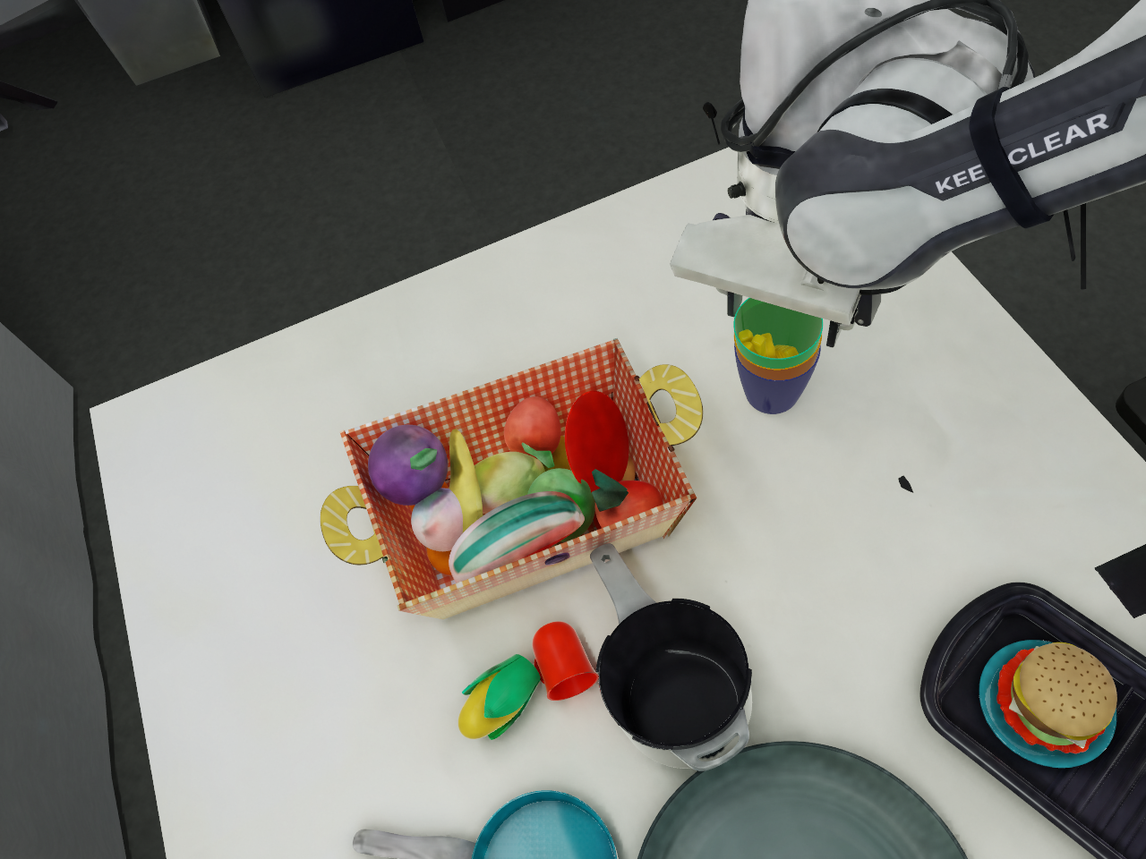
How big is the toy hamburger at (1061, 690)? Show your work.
Actual size ≈ 8.2 cm
Endpoints: (1018, 734), (1095, 657)
Size in the image = sqrt((1095 - 1018)^2 + (734 - 657)^2) = 109 px
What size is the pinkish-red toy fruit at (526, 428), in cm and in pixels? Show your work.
Actual size ≈ 5.1 cm
Endpoints: (506, 423), (560, 436)
Size in the image = sqrt((560 - 506)^2 + (436 - 423)^2) = 56 px
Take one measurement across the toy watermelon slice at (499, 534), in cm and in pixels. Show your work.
Actual size ≈ 11.5 cm
Endpoints: (449, 554), (578, 505)
Size in the image = sqrt((578 - 449)^2 + (554 - 505)^2) = 138 px
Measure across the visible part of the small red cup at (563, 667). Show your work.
Actual size ≈ 6.6 cm
Endpoints: (542, 626), (577, 695)
Size in the image = sqrt((577 - 542)^2 + (695 - 626)^2) = 77 px
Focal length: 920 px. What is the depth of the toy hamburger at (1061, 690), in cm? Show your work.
Depth = focal length * actual size / size in the image = 920 * 8.2 / 109 = 69.2 cm
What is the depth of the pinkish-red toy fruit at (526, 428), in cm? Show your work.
Depth = focal length * actual size / size in the image = 920 * 5.1 / 56 = 83.8 cm
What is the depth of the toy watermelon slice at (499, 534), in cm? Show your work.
Depth = focal length * actual size / size in the image = 920 * 11.5 / 138 = 76.7 cm
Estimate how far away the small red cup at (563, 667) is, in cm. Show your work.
Depth = focal length * actual size / size in the image = 920 * 6.6 / 77 = 78.9 cm
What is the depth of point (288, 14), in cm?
232.6
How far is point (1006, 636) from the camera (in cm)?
76.3
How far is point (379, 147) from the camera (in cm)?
233.4
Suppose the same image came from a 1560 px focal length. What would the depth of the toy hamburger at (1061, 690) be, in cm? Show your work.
Depth = focal length * actual size / size in the image = 1560 * 8.2 / 109 = 117.4 cm
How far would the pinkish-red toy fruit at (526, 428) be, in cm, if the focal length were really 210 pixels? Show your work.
Depth = focal length * actual size / size in the image = 210 * 5.1 / 56 = 19.1 cm
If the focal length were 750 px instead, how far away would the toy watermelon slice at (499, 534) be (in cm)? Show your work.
Depth = focal length * actual size / size in the image = 750 * 11.5 / 138 = 62.5 cm
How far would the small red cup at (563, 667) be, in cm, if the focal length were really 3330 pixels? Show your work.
Depth = focal length * actual size / size in the image = 3330 * 6.6 / 77 = 285.4 cm
